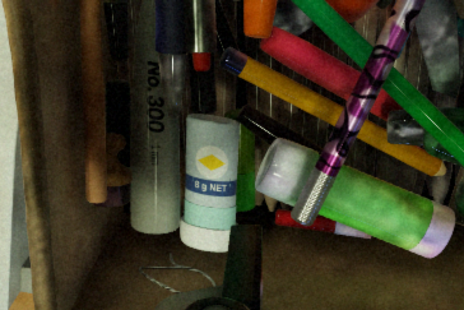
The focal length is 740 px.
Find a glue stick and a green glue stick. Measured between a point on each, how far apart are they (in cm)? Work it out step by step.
Glue stick: pixel (212, 132), depth ≈ 25.3 cm
Green glue stick: pixel (388, 211), depth ≈ 25.9 cm
Difference across the image ≈ 6.7 cm
Depth difference = 25.9 - 25.3 = 0.6 cm
Straight-line distance = √(difference across the image² + depth difference²) = √(6.7² + 0.6²) = 6.7 cm
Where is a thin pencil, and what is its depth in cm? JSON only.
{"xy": [372, 77], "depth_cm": 22.6}
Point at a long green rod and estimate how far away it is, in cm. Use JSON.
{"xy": [422, 110], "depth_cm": 23.6}
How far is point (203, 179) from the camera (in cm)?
26.1
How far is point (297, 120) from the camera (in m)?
0.278
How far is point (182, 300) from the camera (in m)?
0.136
